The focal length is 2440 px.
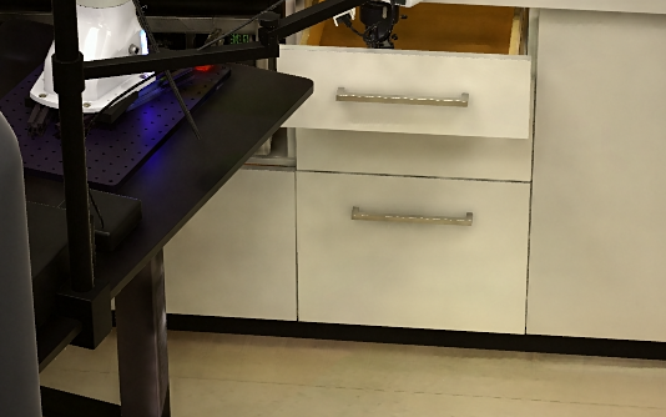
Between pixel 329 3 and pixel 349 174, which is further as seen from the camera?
pixel 349 174

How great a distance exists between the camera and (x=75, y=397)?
4651 mm

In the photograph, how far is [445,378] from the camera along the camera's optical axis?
192.88 inches

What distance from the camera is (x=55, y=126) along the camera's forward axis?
3937mm

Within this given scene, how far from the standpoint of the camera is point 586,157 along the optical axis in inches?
183.37

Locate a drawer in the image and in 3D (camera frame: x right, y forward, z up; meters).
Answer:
(424, 264), at (0.181, 4.816, -0.110)

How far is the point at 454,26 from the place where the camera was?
4.703m

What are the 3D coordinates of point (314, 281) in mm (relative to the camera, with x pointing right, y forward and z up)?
(-36, 4867, -146)

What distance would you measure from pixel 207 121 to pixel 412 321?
3.275 ft

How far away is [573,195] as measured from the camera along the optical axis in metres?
4.701

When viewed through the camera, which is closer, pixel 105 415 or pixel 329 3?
pixel 329 3

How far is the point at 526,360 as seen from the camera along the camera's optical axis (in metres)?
4.956

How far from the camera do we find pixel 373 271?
483.9 centimetres

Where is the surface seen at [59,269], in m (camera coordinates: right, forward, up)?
(-0.392, 3.497, -0.087)

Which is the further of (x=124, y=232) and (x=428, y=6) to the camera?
(x=428, y=6)

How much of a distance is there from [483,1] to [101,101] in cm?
85.7

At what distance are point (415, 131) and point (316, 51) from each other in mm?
235

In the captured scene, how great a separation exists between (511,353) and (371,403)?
0.340 meters
